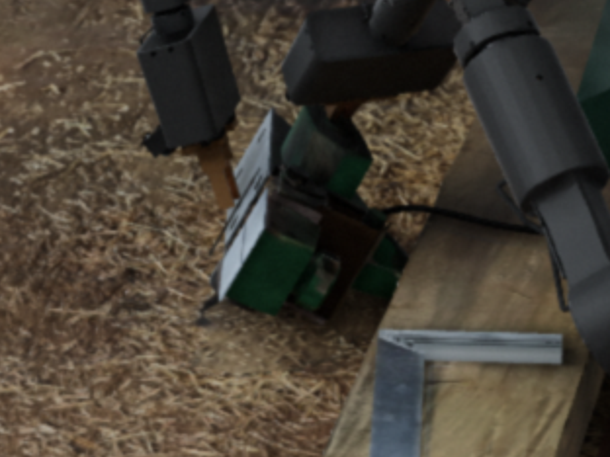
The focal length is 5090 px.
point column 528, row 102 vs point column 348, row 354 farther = Point column 348, row 354.
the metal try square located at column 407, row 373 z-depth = 407 cm.
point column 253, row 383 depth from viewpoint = 425 cm.
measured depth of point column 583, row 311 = 368 cm.
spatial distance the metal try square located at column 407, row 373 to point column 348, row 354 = 25 cm.
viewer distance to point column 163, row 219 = 463 cm.
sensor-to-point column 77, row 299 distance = 442 cm.
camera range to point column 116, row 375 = 426 cm.
